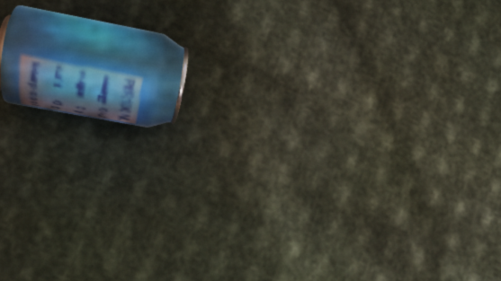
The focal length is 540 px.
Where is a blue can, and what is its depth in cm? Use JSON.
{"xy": [52, 64], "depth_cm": 33.8}
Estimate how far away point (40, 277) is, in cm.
38.4
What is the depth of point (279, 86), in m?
0.429
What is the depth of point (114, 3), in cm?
41.5
